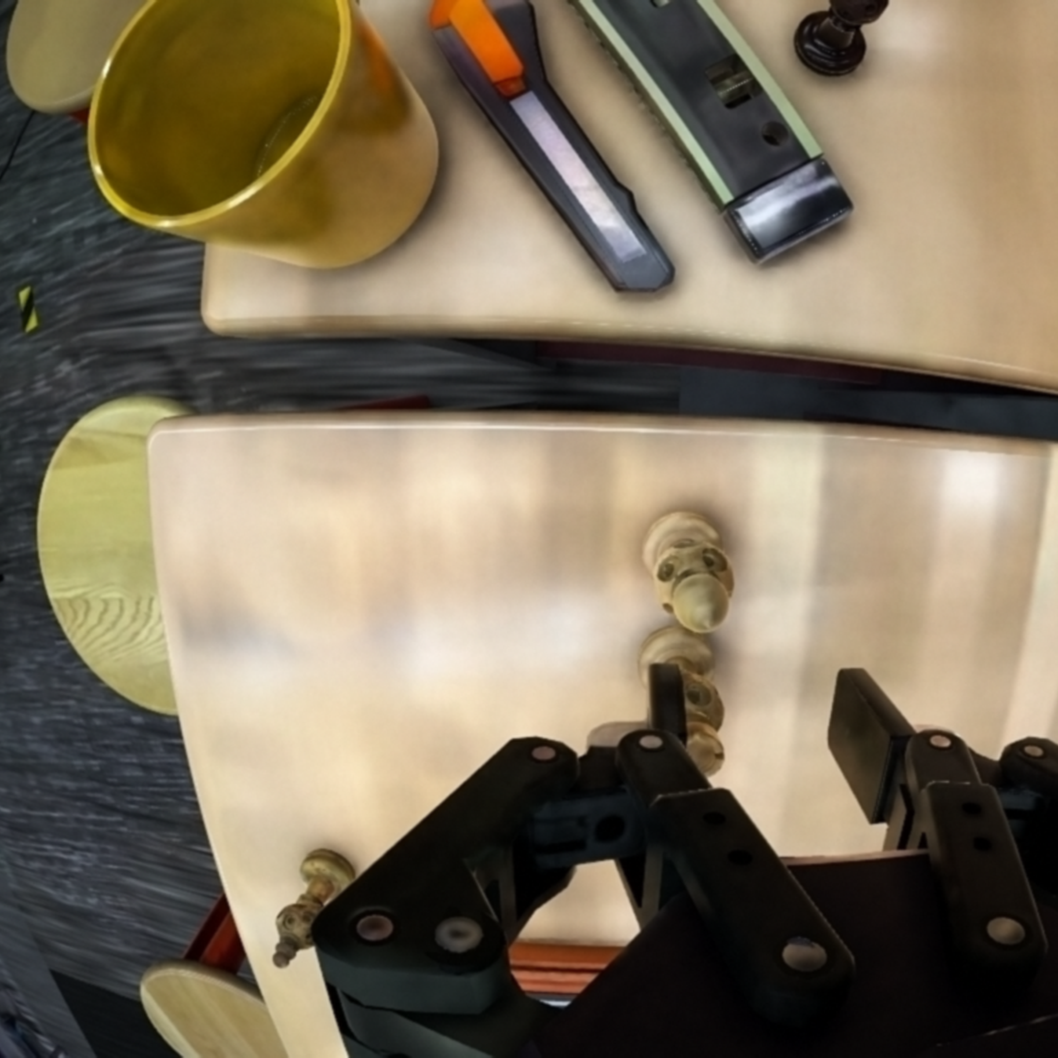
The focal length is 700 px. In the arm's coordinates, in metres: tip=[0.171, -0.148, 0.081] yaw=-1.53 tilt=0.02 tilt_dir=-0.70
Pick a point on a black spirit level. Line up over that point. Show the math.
Black spirit level: pixel (776, 183)
Going straight down, the gripper lands at: (706, 585)
Gap right in the picture ≈ 0.014 m
Gap up in the picture ≈ 0.150 m
Picture right, in the arm's axes = (cos(yaw), sin(yaw)) = (cos(-1.53), sin(-1.53)) = (0.041, -0.999)
Picture up, in the arm's axes = (-sin(yaw), cos(yaw)) = (0.999, 0.041)
Move = gap right × picture right + gap up × picture up = 0.014 × (0.041, -0.999) + 0.150 × (0.999, 0.041) = (0.150, -0.008) m
Goal = tip + move = (0.171, -0.148) + (0.150, -0.008) = (0.321, -0.156) m
Length of the move = √(0.150² + (-0.008)²) = 0.150 m
Lined up to begin with (within 0.02 m)? 0.150 ≥ 0.02, so no
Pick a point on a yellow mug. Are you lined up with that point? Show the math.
Yellow mug: pixel (284, 134)
Going straight down, the gripper lands at: (706, 585)
Gap right in the picture ≈ -0.175 m
Gap up in the picture ≈ 0.174 m
Picture right, in the arm's axes = (cos(yaw), sin(yaw)) = (cos(-1.53), sin(-1.53)) = (0.041, -0.999)
Picture up, in the arm's axes = (-sin(yaw), cos(yaw)) = (0.999, 0.041)
Move = gap right × picture right + gap up × picture up = -0.175 × (0.041, -0.999) + 0.174 × (0.999, 0.041) = (0.167, 0.182) m
Goal = tip + move = (0.171, -0.148) + (0.167, 0.182) = (0.338, 0.034) m
Length of the move = √(0.167² + 0.182²) = 0.247 m
Lined up (within 0.02 m)? 0.247 ≥ 0.02, so no
